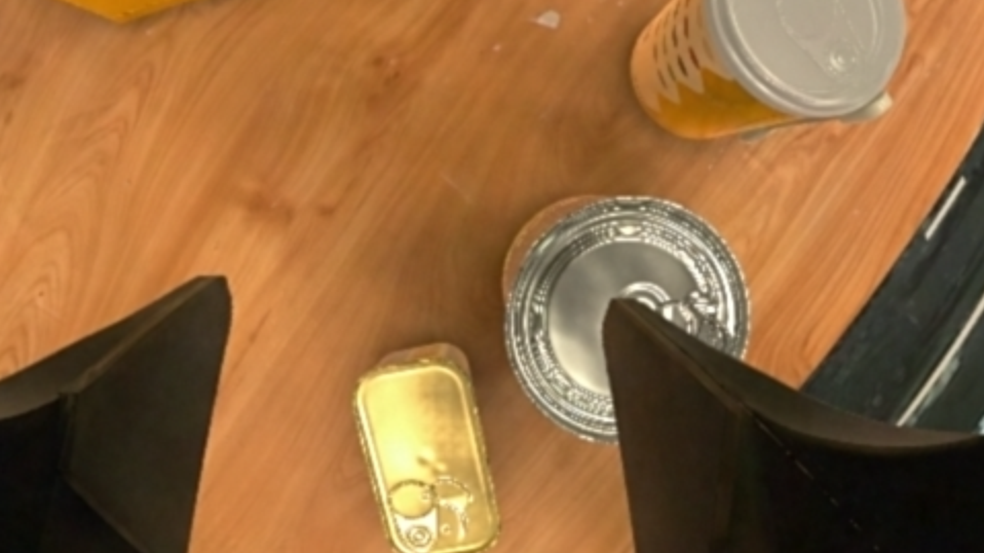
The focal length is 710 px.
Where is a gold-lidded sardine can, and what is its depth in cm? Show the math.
Position in the image: (420, 445)
Edges: (367, 468), (484, 443)
Size in pixels = √((484 - 367)² + (468 - 443)²) = 120 px
Actual size ≈ 5.4 cm
Depth = focal length × actual size / size in pixels = 710 × 5.4 / 120 = 32.0 cm
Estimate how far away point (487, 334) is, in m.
0.351
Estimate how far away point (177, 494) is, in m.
0.119
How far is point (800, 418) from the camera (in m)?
0.082
